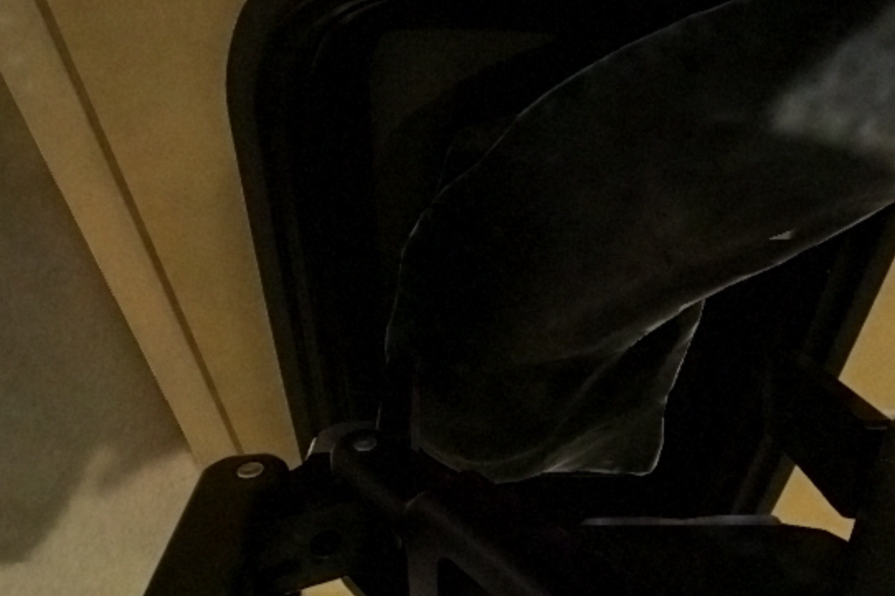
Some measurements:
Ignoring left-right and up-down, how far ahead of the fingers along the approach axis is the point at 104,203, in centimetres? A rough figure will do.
4cm
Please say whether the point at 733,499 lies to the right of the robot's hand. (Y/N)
Y
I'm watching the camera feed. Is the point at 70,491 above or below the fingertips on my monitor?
below
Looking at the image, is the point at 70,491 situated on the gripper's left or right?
left
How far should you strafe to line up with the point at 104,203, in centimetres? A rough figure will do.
left by 14cm
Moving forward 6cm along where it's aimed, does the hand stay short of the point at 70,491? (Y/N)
Y
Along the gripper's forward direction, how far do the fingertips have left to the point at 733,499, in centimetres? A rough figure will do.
2cm
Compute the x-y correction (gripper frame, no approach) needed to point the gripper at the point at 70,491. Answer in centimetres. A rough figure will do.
left by 24cm and down by 13cm
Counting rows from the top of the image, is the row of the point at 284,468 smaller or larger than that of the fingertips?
larger
